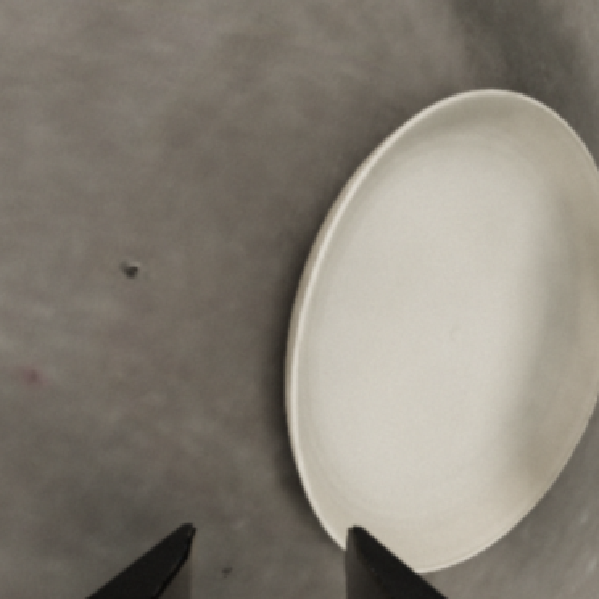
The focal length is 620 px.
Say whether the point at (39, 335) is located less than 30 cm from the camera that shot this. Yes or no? yes
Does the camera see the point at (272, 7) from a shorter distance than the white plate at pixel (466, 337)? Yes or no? yes
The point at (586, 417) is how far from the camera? 29.0 cm
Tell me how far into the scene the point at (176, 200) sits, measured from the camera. 18.2 cm
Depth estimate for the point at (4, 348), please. 15.9 cm
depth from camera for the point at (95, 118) 16.3 cm
